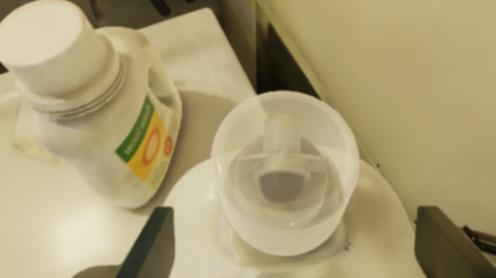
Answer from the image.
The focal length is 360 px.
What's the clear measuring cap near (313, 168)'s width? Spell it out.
fifty-eight millimetres
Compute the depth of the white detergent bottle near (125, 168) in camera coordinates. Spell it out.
three hundred eighteen millimetres
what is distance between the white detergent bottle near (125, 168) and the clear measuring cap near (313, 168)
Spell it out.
two hundred thirty-one millimetres
